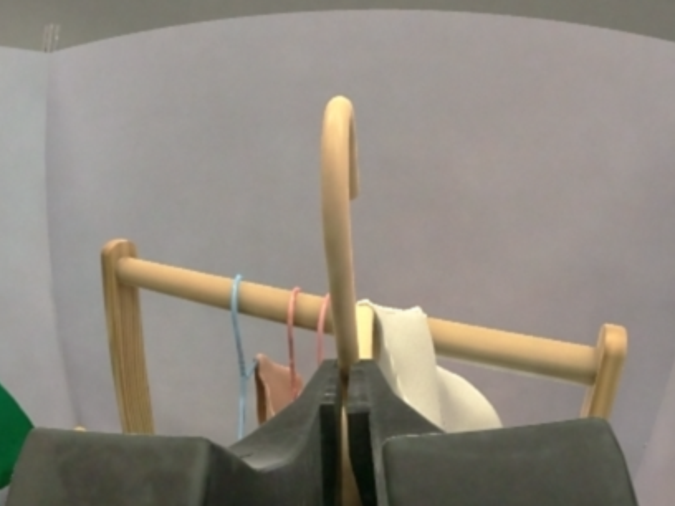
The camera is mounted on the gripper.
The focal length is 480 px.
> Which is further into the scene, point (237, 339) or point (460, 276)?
point (460, 276)
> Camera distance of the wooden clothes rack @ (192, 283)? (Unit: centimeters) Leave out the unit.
45.5
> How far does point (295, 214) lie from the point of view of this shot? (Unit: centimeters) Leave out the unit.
72.7
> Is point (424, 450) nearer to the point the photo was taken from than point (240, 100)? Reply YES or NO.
YES
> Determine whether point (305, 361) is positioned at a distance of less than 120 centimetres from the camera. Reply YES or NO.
YES
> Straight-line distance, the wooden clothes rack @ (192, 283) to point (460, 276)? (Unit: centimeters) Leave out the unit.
37.8
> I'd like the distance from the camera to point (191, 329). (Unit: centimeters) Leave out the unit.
83.2
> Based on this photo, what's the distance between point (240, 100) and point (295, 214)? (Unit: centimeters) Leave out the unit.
20.6
